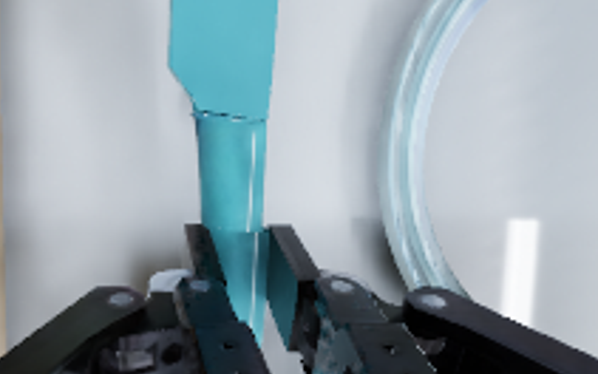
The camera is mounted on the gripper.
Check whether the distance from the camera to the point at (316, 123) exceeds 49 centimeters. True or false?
false

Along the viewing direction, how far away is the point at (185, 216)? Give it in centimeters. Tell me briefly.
The depth at the point at (185, 216) is 19.8 centimeters.

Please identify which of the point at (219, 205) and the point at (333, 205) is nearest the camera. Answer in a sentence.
Checking the point at (219, 205) against the point at (333, 205), the one with less depth is the point at (219, 205).

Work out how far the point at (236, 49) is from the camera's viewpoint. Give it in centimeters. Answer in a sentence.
The estimated depth of the point at (236, 49) from the camera is 16.2 centimeters.

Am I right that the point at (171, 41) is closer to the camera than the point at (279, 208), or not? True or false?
true

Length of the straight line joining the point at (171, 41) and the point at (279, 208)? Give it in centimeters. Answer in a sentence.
The estimated distance from the point at (279, 208) to the point at (171, 41) is 7.6 centimeters.

